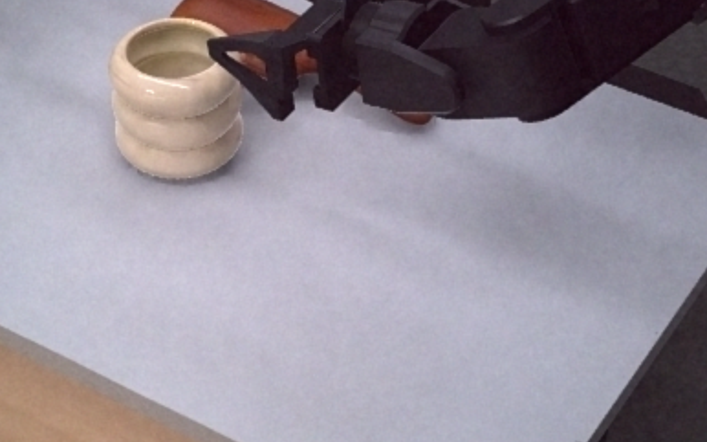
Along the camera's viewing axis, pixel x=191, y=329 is 4.4 ft out.
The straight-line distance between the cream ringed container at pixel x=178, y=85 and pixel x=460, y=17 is 0.8 ft.
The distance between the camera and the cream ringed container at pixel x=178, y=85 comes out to 4.6 ft.
